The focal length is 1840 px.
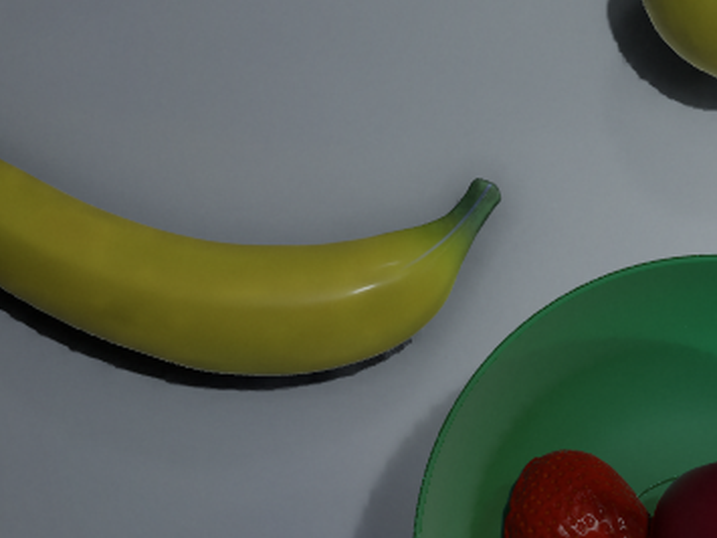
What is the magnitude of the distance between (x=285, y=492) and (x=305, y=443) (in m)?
0.016

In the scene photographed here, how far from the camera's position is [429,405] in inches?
21.55

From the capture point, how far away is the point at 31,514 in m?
0.556

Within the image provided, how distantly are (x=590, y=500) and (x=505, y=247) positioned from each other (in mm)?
96

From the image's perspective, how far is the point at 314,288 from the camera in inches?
20.49

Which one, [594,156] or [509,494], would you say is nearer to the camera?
[509,494]

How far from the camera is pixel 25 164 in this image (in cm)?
57.9

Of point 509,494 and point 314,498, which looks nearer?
point 509,494

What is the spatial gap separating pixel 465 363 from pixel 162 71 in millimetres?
132

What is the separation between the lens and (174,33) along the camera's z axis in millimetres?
581

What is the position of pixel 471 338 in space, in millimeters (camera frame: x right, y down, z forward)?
(34, 21, 550)

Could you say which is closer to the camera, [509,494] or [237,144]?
[509,494]

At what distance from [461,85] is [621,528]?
0.502 feet

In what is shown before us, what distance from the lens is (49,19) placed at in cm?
58.7

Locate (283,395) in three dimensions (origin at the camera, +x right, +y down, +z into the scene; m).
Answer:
(-0.022, 0.038, 0.554)

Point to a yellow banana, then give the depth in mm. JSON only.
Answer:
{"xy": [402, 290], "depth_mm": 523}

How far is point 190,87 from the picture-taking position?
1.893ft

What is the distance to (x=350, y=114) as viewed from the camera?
56.9cm
